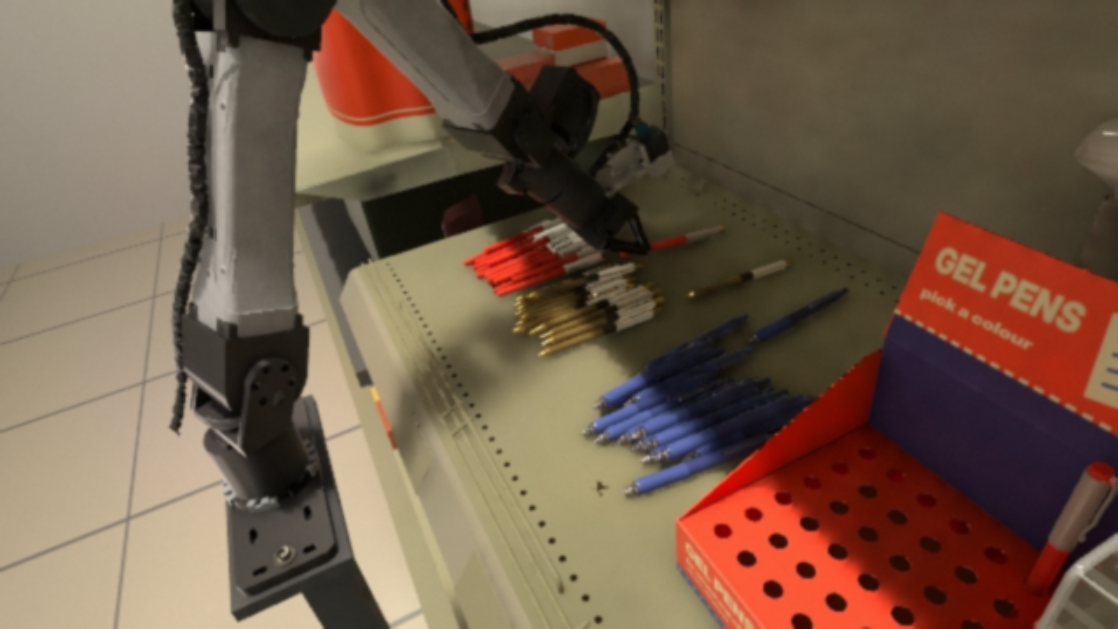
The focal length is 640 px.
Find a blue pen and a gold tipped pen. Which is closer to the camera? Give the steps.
Blue pen: at (612, 416), depth: about 55.3 cm
Gold tipped pen: at (575, 313), depth: about 68.0 cm
Depths: 55.3 < 68.0
Closer: blue pen
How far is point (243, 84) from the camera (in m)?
0.398
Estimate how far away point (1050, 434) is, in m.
0.332
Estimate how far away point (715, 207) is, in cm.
87.6
